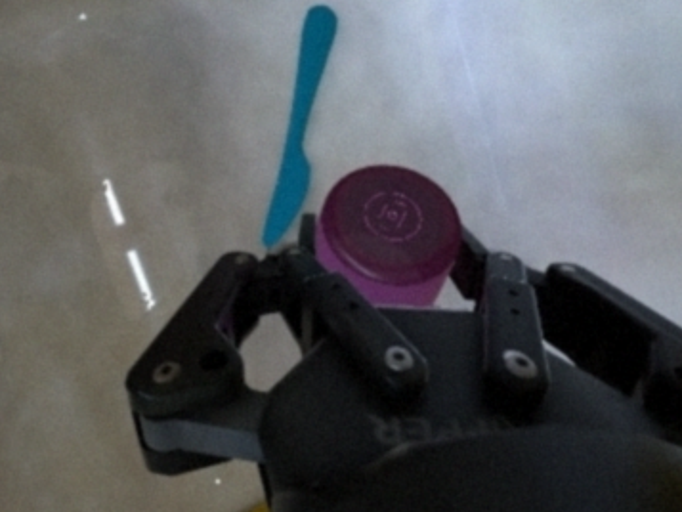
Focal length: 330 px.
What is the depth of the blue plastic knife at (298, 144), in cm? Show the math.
True size ≈ 16.6 cm
Edges: (280, 238), (325, 5)
Apparent size = √((325 − 280)² + (238 − 5)²) = 237 px
Depth = focal length × true size ÷ apparent size = 330 × 16.6 ÷ 237 = 23.1 cm
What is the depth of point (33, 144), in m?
0.213
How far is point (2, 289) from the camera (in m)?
0.214
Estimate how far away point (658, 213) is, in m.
0.180
